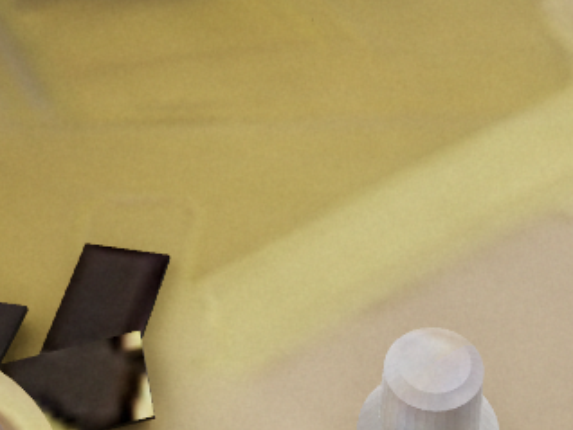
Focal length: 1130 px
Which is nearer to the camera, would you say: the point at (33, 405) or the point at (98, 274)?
the point at (33, 405)
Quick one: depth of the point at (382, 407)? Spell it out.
twenty-one centimetres
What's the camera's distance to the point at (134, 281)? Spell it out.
twenty-nine centimetres
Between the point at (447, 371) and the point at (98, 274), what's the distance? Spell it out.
twelve centimetres
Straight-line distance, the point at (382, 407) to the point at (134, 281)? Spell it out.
ten centimetres
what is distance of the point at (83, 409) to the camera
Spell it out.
twenty-six centimetres
